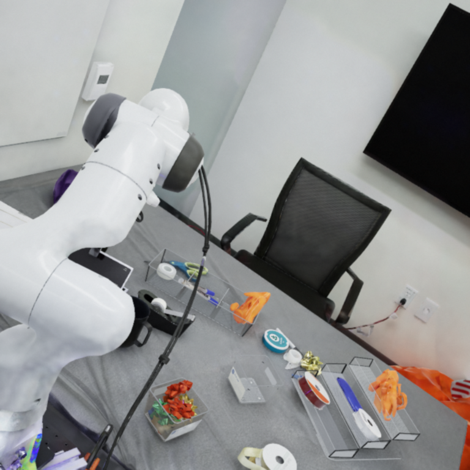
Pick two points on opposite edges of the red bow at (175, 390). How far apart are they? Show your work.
Actual span ≈ 6.0 cm
Opposite edges: (165, 394), (192, 385)
Apparent span = sqrt((192 - 165)^2 + (394 - 385)^2) = 28 px
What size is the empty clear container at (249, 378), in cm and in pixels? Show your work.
Actual span ≈ 13.0 cm
Opposite edges: (242, 355), (266, 402)
Apparent span = sqrt((266 - 242)^2 + (402 - 355)^2) = 53 px
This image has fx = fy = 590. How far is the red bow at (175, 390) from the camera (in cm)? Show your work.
Distance from the camera = focal length * actual span / apparent span = 590 * 6.0 / 28 = 126.4 cm
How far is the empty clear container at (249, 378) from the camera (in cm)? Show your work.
Distance from the camera = focal length * actual span / apparent span = 590 * 13.0 / 53 = 144.7 cm
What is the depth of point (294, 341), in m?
1.750
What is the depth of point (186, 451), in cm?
123.9
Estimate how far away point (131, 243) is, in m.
1.812
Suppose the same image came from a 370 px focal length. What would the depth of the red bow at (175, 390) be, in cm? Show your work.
Distance from the camera = focal length * actual span / apparent span = 370 * 6.0 / 28 = 79.3 cm
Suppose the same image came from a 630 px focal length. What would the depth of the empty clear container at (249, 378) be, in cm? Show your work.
Distance from the camera = focal length * actual span / apparent span = 630 * 13.0 / 53 = 154.5 cm
